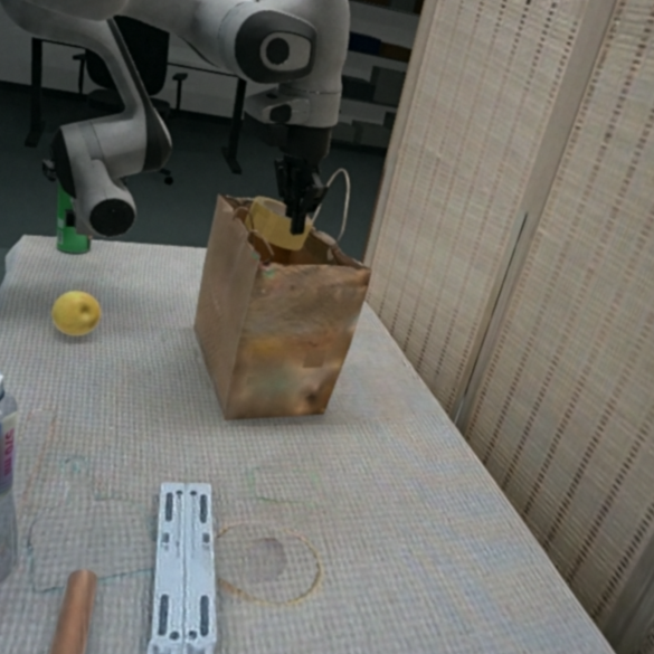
- Which one is closer up, the yellow pear at pixel (79, 320) or the brown paper bag at pixel (301, 297)?
- The brown paper bag
- Please give distance of the folded laptop stand at pixel (190, 553) from the brown paper bag at pixel (301, 297). In centimetres, please.
- 36.5cm
- The yellow pear at pixel (79, 320) to the point at (214, 347), how far? In centimetres, please.
- 22.3cm
- Find out if the folded laptop stand at pixel (190, 553) is farther than 50cm from the camera
- Yes
- In this image, which is closer: the point at (192, 580) or the point at (214, 347)?
- The point at (192, 580)
- Estimate the distance from the camera to the point at (366, 285). In centimetres, please.
- 95.7cm
- Estimate the distance from the camera to the point at (324, 399). In centimetres, please.
- 103.4cm
- How far is the point at (324, 399) away from the point at (105, 37)? In centimetres, please.
- 63.4cm
